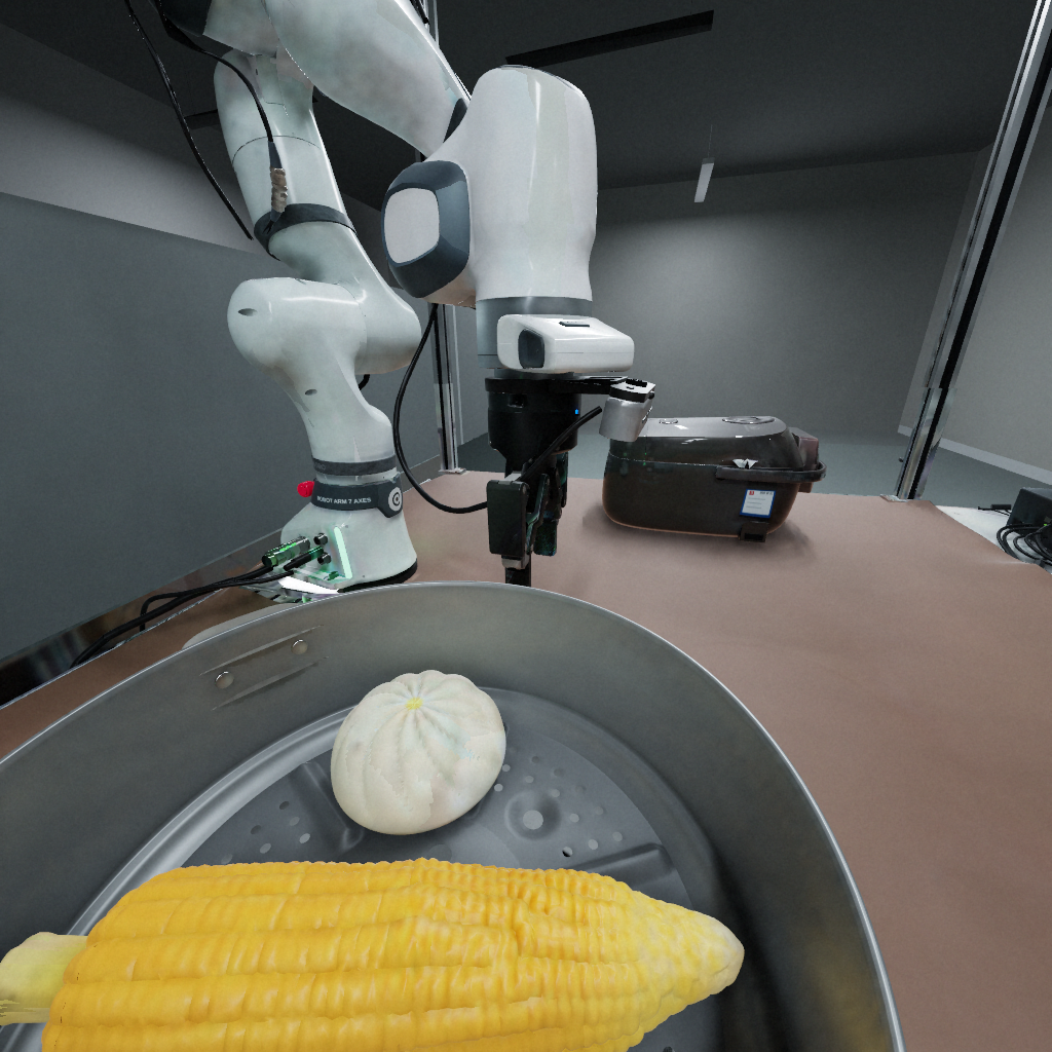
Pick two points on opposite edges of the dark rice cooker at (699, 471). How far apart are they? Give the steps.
Real size ≈ 36.0 cm
Edges: (606, 461), (812, 485)
Apparent size = √((812 - 606)² + (485 - 461)²) = 207 px
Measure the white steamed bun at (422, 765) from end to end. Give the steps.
Real size ≈ 6.9 cm
Edges: (382, 684), (450, 821)
Apparent size = √((450 - 382)² + (821 - 684)²) = 153 px
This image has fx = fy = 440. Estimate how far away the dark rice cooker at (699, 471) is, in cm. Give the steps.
Depth = focal length × real size / apparent size = 440 × 36.0 / 207 = 76.5 cm
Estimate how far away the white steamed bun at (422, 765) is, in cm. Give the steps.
Depth = focal length × real size / apparent size = 440 × 6.9 / 153 = 19.8 cm
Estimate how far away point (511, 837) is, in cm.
18.9
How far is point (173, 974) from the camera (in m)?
0.11
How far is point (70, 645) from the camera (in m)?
0.92
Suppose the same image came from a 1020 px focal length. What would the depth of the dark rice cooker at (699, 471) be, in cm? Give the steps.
Depth = focal length × real size / apparent size = 1020 × 36.0 / 207 = 177.4 cm
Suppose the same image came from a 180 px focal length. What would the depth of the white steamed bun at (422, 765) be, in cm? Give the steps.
Depth = focal length × real size / apparent size = 180 × 6.9 / 153 = 8.1 cm
